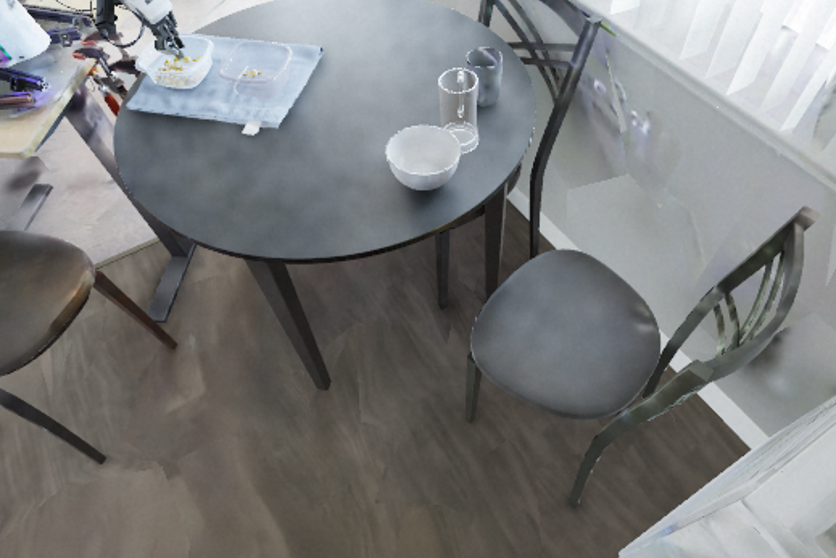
Hey, how wide's the white bowl at (429, 158)?
[a] 16 cm
[b] 29 cm
a
Which is nearer in depth, the clear plastic container at (198, 49) or the clear glass mug at (463, 115)?
[a] the clear glass mug
[b] the clear plastic container
a
